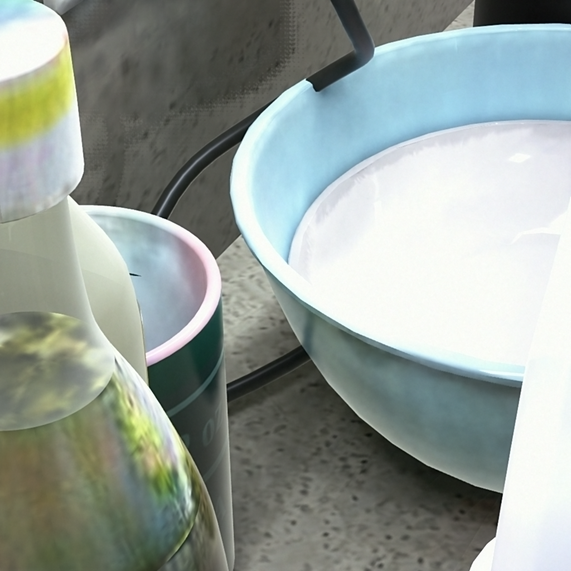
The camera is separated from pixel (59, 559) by 26.1 cm.
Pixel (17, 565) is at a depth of 26.0 cm.
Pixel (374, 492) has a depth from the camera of 52.1 cm.
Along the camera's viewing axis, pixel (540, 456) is 12.5 cm out.
